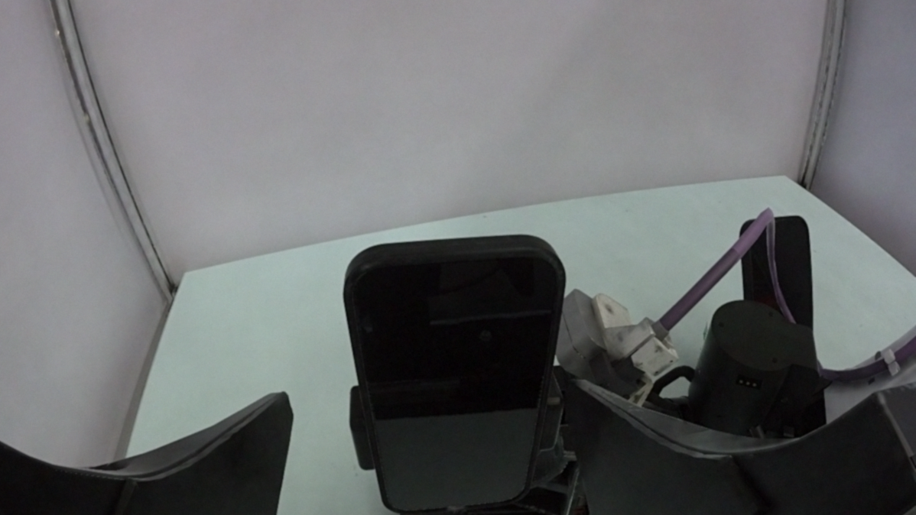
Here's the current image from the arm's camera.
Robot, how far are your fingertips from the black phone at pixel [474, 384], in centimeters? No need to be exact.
5 cm

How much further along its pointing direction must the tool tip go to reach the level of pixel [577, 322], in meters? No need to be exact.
0.07 m

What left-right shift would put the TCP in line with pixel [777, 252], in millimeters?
Right 281 mm

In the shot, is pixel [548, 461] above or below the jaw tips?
Below

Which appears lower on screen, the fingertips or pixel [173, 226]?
The fingertips

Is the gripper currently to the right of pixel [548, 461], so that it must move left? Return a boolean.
False

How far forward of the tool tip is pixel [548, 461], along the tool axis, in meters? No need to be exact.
0.03 m

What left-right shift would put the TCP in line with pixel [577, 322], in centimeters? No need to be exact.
Right 8 cm

